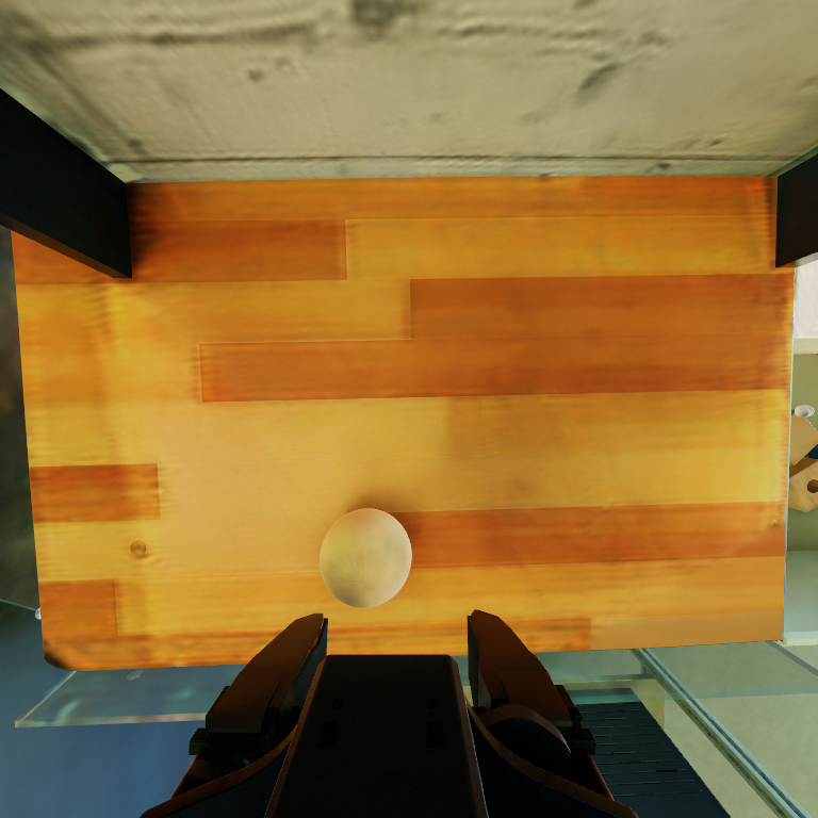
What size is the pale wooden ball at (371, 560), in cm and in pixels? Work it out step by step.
Actual span ≈ 4.0 cm
Edges: (325, 537), (406, 578)
Apparent span = √((406 − 325)² + (578 − 537)²) = 91 px
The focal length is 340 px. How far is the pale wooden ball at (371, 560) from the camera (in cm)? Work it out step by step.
Distance from the camera = focal length × actual span ÷ apparent span = 340 × 4.0 ÷ 91 = 14.9 cm
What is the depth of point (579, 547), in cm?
18.2
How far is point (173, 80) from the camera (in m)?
0.11
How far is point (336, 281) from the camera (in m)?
0.17
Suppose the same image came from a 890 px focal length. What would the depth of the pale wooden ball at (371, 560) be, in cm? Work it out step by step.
Distance from the camera = focal length × actual span ÷ apparent span = 890 × 4.0 ÷ 91 = 39.1 cm
